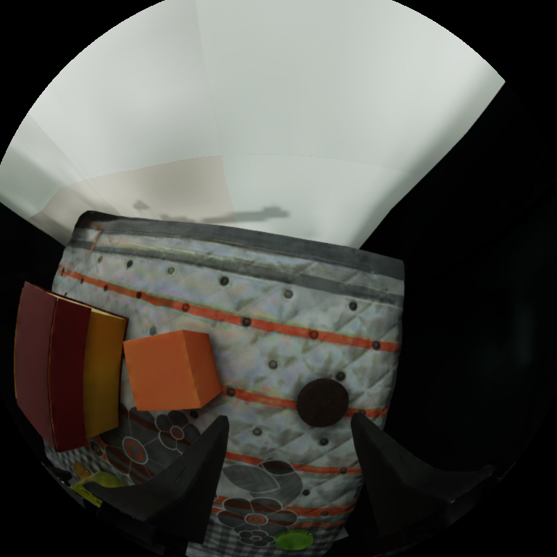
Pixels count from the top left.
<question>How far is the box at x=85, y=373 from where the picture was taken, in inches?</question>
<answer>That's 4.6 in.</answer>
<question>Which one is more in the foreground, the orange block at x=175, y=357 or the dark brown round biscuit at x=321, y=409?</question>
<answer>The orange block sits closer.</answer>
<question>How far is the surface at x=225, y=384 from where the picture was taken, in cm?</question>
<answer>About 17.0 cm.</answer>
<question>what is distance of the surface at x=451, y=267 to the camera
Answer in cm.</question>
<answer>Estimated at 27.8 cm.</answer>
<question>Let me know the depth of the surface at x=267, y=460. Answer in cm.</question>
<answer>Roughly 14.6 cm from the viewpoint.</answer>
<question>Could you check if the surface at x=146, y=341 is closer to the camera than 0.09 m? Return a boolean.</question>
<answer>False</answer>
